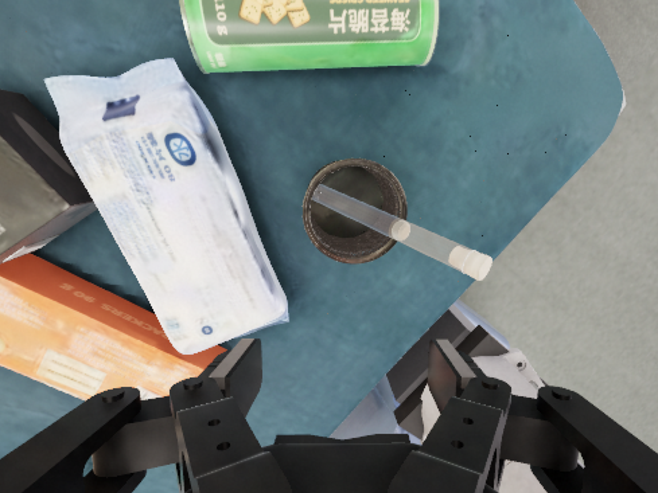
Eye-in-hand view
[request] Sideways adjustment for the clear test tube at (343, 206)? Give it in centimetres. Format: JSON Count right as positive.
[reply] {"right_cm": -0.4}
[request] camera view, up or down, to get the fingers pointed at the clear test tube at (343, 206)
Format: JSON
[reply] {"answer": "up"}
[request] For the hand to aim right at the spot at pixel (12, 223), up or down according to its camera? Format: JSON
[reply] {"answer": "up"}
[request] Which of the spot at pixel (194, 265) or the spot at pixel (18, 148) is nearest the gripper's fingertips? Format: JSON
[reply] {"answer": "spot at pixel (194, 265)"}
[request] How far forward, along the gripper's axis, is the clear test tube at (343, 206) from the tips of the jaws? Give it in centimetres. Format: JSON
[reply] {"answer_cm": 19.5}
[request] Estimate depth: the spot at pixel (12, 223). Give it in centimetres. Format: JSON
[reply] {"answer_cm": 27.2}
